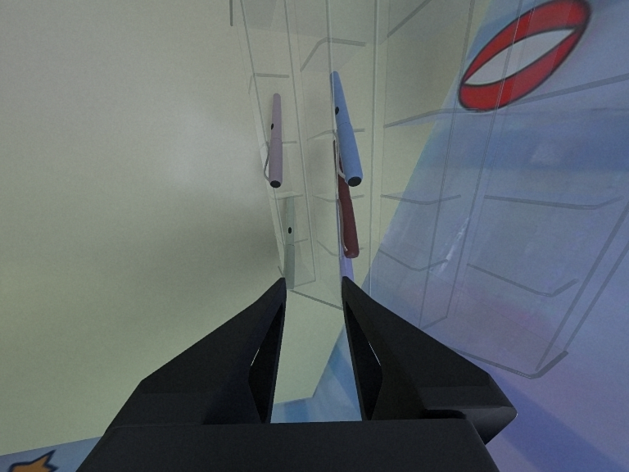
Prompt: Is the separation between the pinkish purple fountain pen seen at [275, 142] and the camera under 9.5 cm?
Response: Nope.

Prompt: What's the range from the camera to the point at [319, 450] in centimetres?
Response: 3.1 cm.

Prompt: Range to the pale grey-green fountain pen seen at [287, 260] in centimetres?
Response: 22.5 cm.

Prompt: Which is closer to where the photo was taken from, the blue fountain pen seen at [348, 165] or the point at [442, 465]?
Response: The point at [442, 465].

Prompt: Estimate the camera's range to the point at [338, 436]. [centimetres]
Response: 3.2 cm.

